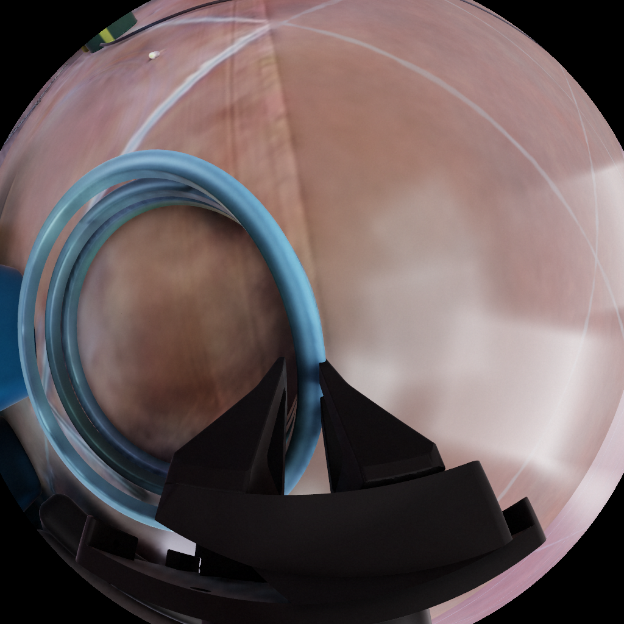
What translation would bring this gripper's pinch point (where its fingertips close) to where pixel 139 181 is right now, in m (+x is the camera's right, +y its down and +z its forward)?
(-0.123, -0.123, 0.012)

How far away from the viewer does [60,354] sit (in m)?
0.140

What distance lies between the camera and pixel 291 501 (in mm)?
34

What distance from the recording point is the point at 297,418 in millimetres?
105

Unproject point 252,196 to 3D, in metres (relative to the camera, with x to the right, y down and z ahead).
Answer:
(-0.027, -0.053, 0.100)

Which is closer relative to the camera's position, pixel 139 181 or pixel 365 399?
pixel 365 399

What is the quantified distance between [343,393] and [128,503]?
19.9 cm

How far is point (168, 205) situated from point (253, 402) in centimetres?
18.1

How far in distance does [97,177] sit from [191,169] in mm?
80

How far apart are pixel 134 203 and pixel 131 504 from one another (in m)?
0.244

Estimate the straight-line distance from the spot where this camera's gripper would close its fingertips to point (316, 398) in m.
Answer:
0.019

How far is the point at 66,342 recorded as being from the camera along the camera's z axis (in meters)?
0.150

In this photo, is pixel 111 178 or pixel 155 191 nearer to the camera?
pixel 111 178

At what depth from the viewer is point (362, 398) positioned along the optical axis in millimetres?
69

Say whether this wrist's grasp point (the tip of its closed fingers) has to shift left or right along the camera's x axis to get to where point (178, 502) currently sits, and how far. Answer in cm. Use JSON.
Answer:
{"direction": "left", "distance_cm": 2.1}

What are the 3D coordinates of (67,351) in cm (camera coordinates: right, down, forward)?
(-24.4, 4.0, 15.0)

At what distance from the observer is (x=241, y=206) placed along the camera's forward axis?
10.0 cm

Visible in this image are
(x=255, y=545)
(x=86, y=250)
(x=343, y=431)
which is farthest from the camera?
(x=86, y=250)

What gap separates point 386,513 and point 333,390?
0.045m

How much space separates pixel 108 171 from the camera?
96 millimetres

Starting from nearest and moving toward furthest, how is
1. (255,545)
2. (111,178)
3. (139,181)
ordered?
(255,545)
(111,178)
(139,181)

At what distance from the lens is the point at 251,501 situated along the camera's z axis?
3.4 centimetres

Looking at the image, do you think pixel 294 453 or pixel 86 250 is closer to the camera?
pixel 294 453

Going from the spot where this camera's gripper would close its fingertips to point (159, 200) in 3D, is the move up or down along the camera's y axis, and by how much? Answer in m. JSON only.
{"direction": "up", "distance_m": 0.115}

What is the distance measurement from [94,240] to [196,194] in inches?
4.81

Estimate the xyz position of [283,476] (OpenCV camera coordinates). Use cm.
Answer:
(-1.2, 6.7, 8.3)

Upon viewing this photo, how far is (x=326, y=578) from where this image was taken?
0.88 inches
